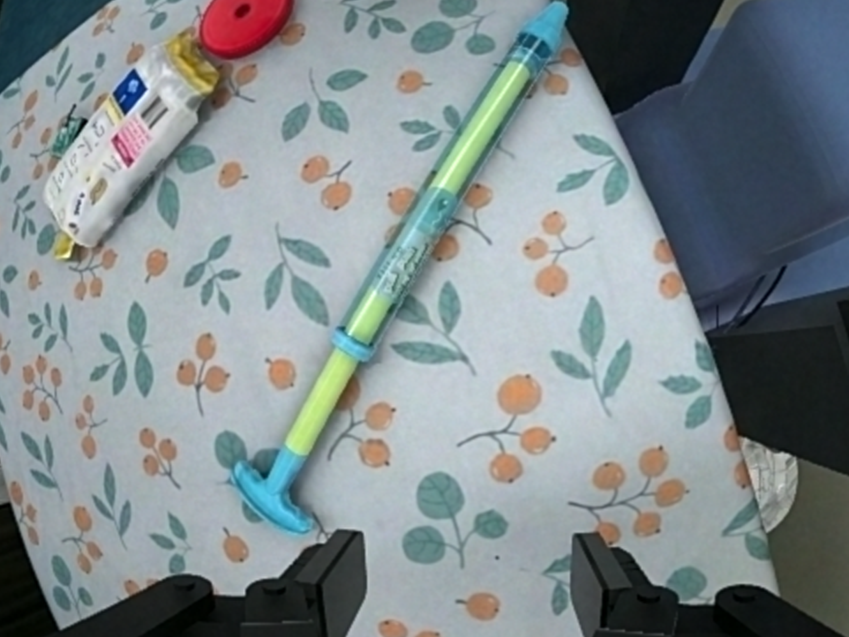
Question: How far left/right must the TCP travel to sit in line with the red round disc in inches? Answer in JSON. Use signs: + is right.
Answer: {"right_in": -8.0}

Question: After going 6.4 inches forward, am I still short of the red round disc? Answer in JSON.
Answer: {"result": true}

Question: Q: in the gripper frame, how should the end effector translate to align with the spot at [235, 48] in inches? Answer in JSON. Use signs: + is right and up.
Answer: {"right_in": -8.5, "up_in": 12.1}

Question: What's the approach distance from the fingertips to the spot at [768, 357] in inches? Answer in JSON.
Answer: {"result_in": 12.8}

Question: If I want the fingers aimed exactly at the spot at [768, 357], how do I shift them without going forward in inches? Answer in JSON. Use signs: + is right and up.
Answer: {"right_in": 11.3, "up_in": 1.5}

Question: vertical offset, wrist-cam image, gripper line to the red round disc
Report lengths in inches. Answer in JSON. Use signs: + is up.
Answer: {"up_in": 12.8}

